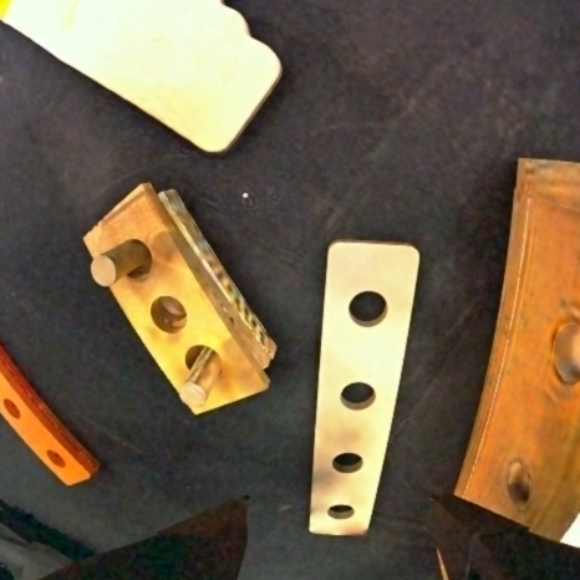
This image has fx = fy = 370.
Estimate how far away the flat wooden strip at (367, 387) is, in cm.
13.8
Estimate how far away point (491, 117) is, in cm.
10.4
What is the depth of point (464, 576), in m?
0.069
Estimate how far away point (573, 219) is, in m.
0.081
